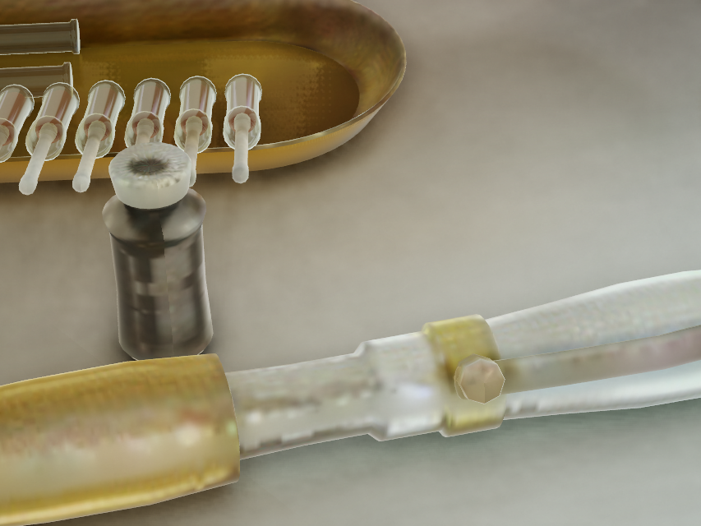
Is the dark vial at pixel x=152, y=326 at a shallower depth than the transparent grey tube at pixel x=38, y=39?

yep

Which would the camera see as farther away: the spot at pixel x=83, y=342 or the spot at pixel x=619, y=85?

the spot at pixel x=619, y=85

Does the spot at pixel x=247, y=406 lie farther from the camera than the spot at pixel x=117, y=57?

nope

